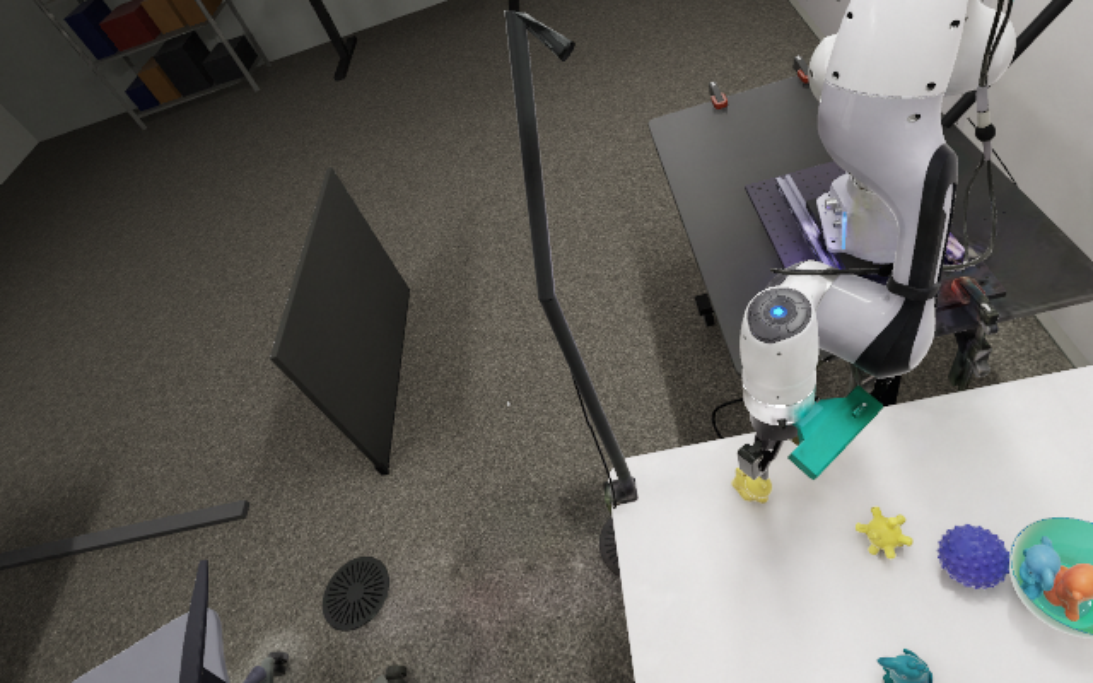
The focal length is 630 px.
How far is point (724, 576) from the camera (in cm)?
100.0
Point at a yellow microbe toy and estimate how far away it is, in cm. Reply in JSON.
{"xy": [880, 535], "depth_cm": 92.5}
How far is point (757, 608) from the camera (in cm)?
95.7
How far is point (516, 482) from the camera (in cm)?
196.0
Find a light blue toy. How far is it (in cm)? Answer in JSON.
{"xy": [1046, 559], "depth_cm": 80.6}
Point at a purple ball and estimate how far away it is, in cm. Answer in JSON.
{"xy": [967, 543], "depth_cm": 85.9}
